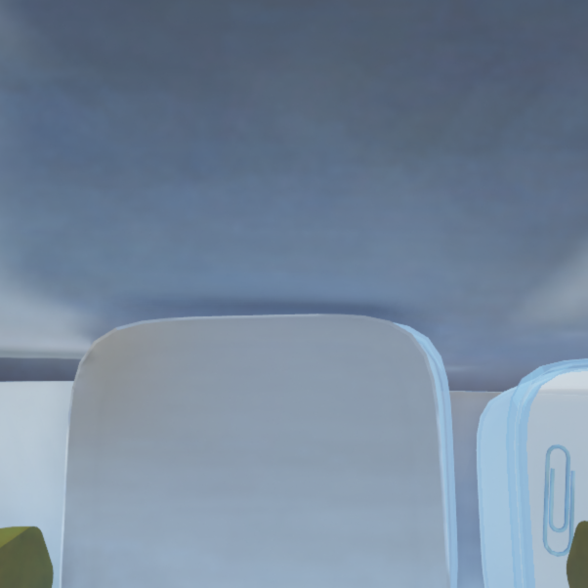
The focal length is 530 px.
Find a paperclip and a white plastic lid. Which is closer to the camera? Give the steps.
Paperclip: pixel (567, 452), depth: about 15.4 cm
White plastic lid: pixel (330, 558), depth: about 10.9 cm
Depths: 10.9 < 15.4
Answer: white plastic lid
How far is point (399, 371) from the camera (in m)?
0.116
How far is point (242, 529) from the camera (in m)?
0.110
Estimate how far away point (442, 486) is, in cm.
11.2
